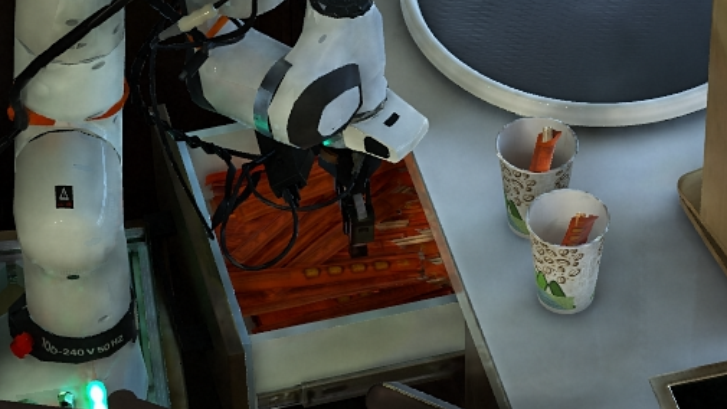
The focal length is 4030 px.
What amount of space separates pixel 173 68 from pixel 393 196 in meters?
0.69

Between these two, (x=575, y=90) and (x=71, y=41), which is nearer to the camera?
(x=71, y=41)

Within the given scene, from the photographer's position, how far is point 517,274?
4.35 meters

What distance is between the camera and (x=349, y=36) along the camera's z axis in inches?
166.75

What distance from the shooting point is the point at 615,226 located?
439.9cm

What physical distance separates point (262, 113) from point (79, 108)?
0.29 metres

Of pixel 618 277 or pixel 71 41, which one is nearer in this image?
pixel 71 41

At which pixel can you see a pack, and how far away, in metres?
(308, 274), 4.530 metres

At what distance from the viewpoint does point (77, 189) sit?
4.03 metres

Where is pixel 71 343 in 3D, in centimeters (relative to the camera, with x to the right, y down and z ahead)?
(-30.7, 14.6, 422.4)

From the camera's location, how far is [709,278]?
4.34 meters

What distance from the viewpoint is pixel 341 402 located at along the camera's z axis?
17.706 ft

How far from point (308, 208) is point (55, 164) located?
357 millimetres

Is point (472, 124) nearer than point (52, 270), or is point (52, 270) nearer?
point (52, 270)

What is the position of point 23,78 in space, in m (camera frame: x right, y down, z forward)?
(-0.332, -0.123, 3.936)

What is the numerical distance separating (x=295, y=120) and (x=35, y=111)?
323 mm

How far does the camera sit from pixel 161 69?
17.095 feet

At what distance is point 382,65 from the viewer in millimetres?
4297
